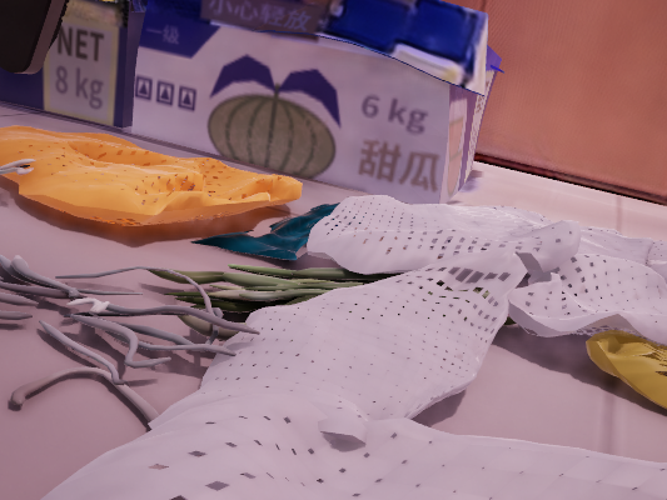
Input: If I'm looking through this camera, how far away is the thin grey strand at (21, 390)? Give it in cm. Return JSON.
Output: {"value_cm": 39.4}
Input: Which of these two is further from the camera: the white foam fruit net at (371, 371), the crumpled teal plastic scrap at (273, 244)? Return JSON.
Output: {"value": "crumpled teal plastic scrap"}
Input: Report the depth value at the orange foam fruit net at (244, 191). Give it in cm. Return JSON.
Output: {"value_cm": 77.1}
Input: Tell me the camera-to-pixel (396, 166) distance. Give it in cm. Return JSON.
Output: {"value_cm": 96.4}
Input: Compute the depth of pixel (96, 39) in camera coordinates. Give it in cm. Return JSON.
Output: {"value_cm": 105.8}
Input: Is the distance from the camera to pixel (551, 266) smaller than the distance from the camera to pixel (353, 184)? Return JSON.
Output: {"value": true}
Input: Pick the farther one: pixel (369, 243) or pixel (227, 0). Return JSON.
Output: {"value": "pixel (227, 0)"}
